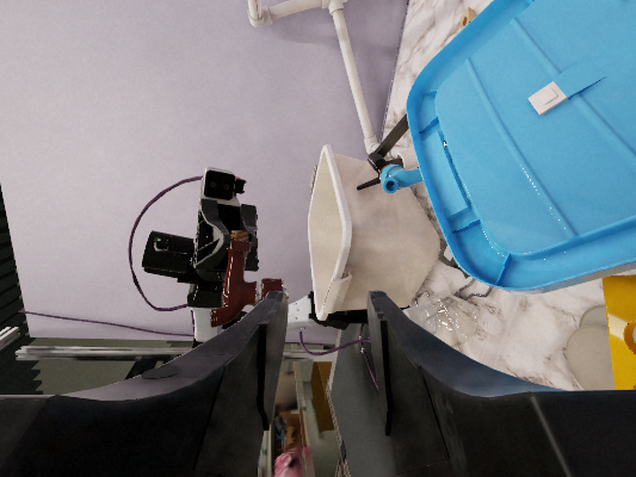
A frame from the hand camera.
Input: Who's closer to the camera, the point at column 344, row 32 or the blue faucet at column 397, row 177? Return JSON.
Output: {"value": "blue faucet at column 397, row 177"}
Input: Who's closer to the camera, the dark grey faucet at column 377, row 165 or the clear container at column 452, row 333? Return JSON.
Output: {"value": "clear container"}
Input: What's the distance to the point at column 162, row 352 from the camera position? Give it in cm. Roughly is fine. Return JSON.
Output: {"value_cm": 101}
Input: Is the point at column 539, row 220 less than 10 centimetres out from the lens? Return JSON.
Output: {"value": false}
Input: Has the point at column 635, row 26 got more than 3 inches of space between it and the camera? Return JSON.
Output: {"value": true}
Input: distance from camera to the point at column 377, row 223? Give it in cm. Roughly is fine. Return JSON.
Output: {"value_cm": 46}
